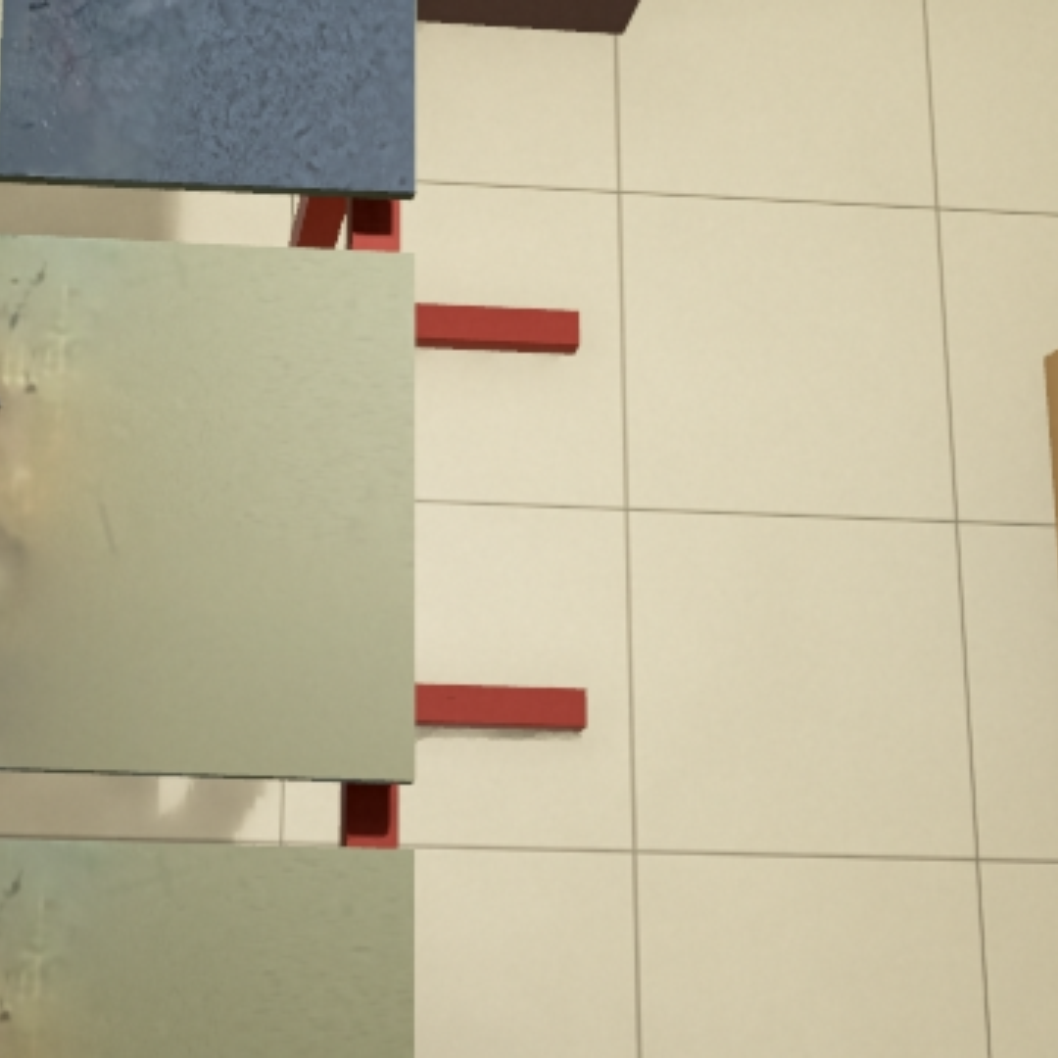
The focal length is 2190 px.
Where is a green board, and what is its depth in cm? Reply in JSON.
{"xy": [227, 483], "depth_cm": 161.1}
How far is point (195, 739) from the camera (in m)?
1.56
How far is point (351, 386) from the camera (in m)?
1.64
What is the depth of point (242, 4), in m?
1.71
